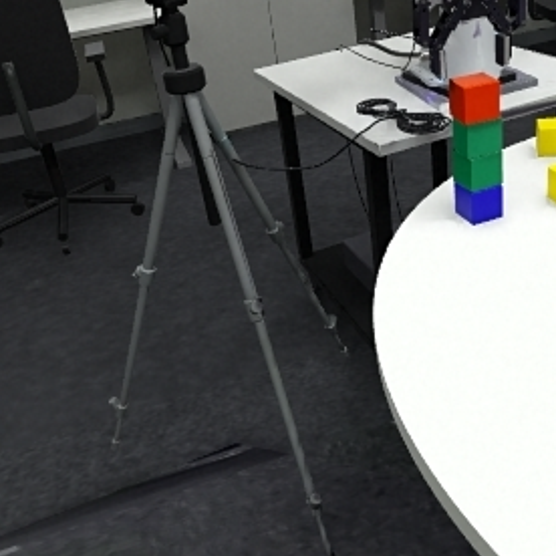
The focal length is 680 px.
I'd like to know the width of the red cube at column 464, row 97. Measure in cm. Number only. 6.3
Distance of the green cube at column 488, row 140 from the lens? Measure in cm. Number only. 89.7
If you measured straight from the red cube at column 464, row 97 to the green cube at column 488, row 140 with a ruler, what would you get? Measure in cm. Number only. 7.4
